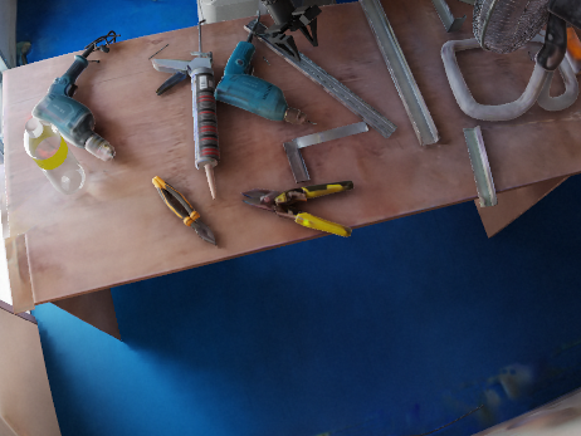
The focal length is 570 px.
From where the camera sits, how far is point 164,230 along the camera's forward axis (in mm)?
1207

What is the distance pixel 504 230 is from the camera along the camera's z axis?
2023 mm

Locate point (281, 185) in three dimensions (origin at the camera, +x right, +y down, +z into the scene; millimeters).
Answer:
(-21, -72, 1257)

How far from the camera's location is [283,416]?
176.7cm

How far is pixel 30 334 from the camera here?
171.8 cm

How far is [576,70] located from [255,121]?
2.916 ft

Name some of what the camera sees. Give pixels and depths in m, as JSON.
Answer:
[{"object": "grey metal channel", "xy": [328, 84], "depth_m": 1.347}, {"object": "clear bottle", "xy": [64, 171], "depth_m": 1.114}, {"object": "caulking gun", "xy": [208, 156], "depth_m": 1.212}, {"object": "teal corded drill", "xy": [252, 92], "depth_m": 1.258}]

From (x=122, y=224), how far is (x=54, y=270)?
0.599ft

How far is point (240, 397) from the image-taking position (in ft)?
5.839

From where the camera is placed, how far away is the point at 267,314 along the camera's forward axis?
1874 mm

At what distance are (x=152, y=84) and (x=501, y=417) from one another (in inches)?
60.61

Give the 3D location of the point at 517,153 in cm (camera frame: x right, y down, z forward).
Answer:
(56.1, -16.1, 132.4)

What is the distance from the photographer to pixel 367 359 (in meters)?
1.842

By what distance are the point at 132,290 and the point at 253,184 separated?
83.2 cm

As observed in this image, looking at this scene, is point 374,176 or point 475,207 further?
point 475,207

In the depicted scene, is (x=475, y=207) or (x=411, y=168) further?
(x=475, y=207)

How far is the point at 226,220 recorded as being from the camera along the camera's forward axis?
1223 millimetres

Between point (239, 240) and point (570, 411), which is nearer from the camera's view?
point (239, 240)
